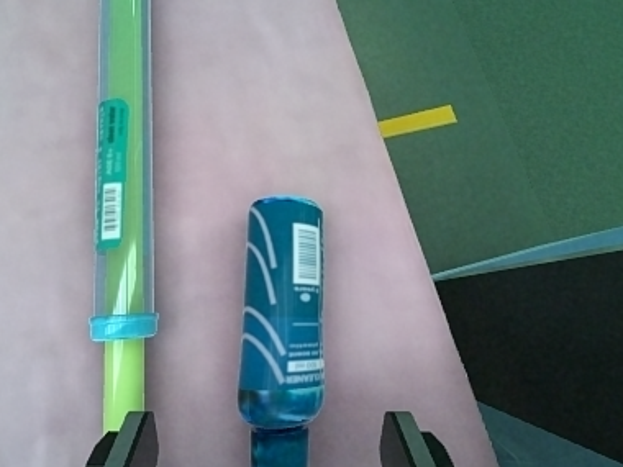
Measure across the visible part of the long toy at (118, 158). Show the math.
True size ≈ 2.7 cm
Opposite edges: (97, 158), (152, 158)
Size in pixels = 152 − 97 = 55 px
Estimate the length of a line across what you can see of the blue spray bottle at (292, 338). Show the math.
True size ≈ 3.7 cm
Opposite edges: (242, 338), (322, 338)
Size in pixels = 322 − 242 = 80 px
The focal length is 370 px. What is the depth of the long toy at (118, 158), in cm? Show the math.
Distance from the camera = focal length × true size ÷ size in pixels = 370 × 2.7 ÷ 55 = 18.2 cm
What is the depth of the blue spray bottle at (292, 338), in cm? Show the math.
Distance from the camera = focal length × true size ÷ size in pixels = 370 × 3.7 ÷ 80 = 17.1 cm
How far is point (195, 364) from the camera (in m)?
0.197
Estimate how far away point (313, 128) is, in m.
0.224
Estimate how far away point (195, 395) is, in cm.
19.3
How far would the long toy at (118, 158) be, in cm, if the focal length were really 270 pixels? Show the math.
Distance from the camera = focal length × true size ÷ size in pixels = 270 × 2.7 ÷ 55 = 13.3 cm
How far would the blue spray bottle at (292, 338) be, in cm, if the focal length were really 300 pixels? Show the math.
Distance from the camera = focal length × true size ÷ size in pixels = 300 × 3.7 ÷ 80 = 13.9 cm
